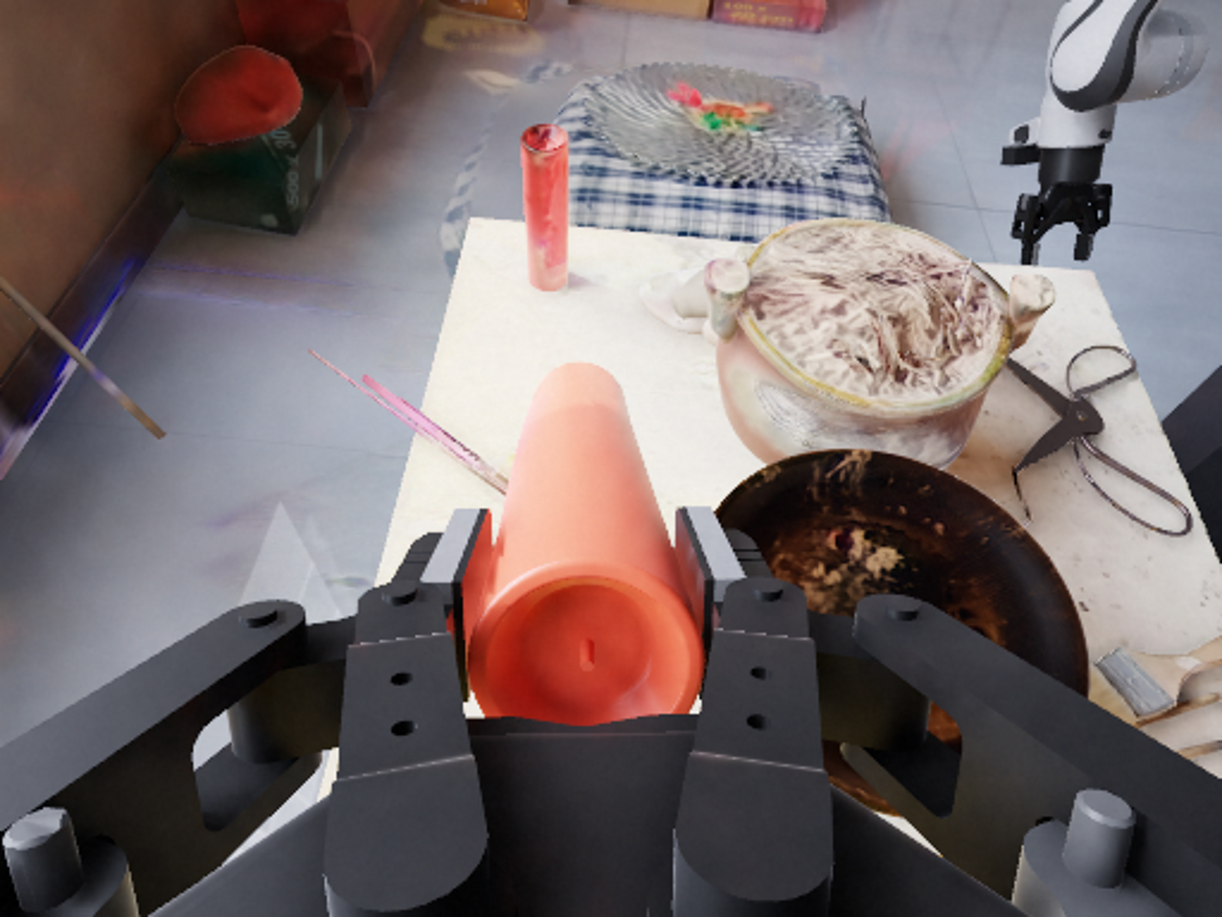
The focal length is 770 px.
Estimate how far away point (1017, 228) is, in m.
1.071
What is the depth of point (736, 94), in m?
1.438
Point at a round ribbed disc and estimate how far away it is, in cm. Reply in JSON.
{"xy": [779, 115], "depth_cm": 139.7}
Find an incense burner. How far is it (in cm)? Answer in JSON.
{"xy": [853, 378], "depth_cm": 44.9}
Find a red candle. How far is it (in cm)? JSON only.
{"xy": [581, 524], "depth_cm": 13.2}
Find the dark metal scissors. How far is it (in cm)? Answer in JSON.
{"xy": [1075, 428], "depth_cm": 61.4}
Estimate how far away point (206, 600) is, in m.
1.028
